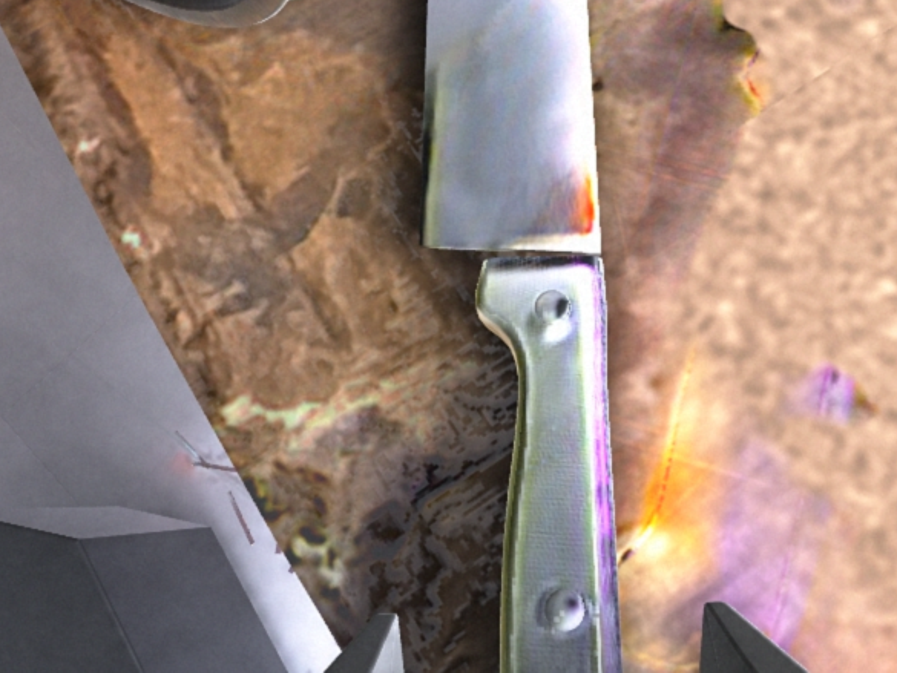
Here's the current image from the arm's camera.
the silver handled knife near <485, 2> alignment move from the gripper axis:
Left 0.4 inches, then up 3.4 inches
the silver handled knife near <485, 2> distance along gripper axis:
2.9 inches
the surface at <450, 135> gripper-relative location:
Left 0.7 inches, then up 2.5 inches, then forward 2.2 inches
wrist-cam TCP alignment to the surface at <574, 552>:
Right 0.2 inches, then up 0.3 inches
